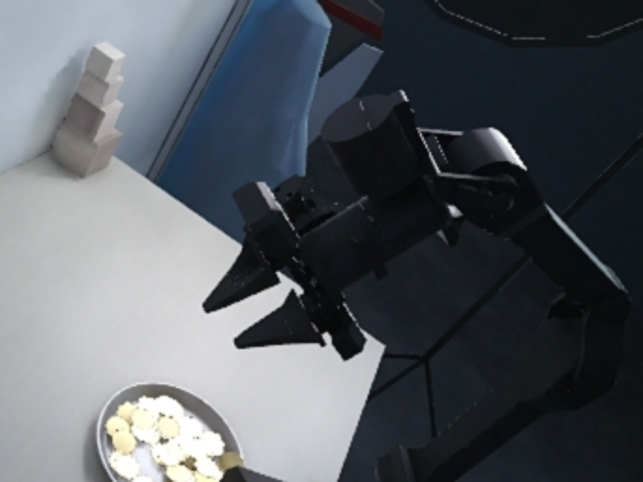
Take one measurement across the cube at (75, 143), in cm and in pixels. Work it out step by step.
Actual size ≈ 10.6 cm
Edge pixels: (56, 134), (110, 159)
Apparent size = √((110 − 56)² + (159 − 134)²) = 60 px
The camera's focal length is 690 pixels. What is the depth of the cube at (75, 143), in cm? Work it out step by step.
Distance = focal length × actual size ÷ apparent size = 690 × 10.6 ÷ 60 = 121.9 cm
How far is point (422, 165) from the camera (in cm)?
53.0
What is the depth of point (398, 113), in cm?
51.2
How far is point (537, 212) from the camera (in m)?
0.548
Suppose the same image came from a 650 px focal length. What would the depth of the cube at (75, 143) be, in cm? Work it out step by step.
Distance = focal length × actual size ÷ apparent size = 650 × 10.6 ÷ 60 = 114.8 cm
